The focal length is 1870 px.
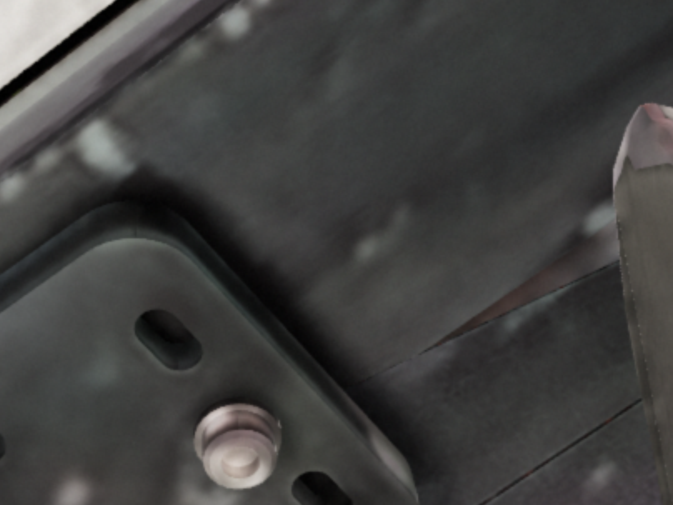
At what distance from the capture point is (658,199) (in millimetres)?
136

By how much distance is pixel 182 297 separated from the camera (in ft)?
0.81

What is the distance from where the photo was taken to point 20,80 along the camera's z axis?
326mm

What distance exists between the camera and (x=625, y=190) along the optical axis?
5.76 inches

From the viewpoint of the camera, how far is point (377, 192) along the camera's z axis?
25.9cm

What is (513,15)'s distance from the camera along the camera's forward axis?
0.814 feet

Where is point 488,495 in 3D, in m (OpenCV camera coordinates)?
(0.023, 0.037, 0.284)

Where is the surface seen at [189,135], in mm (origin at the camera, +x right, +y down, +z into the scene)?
(-20, -16, 251)

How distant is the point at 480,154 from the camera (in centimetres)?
25.8

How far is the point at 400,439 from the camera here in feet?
0.92

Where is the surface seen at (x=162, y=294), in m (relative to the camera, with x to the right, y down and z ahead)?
(-0.023, 0.006, 0.247)

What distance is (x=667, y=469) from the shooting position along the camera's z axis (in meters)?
0.14
